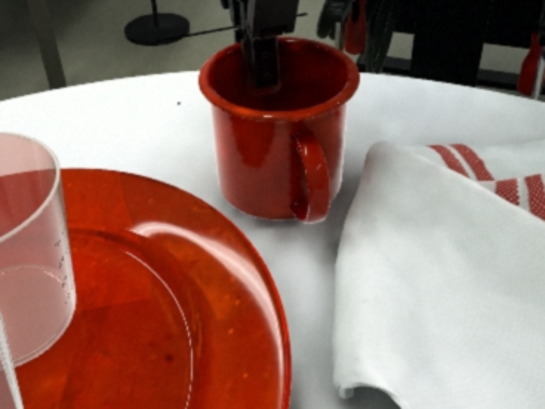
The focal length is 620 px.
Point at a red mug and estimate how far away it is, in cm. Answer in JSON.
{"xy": [270, 150], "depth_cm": 33.8}
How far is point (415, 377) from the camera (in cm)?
26.0
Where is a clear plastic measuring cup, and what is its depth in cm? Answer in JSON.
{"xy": [5, 202], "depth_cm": 30.7}
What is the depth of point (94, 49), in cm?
216.2
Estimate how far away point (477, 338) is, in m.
0.282
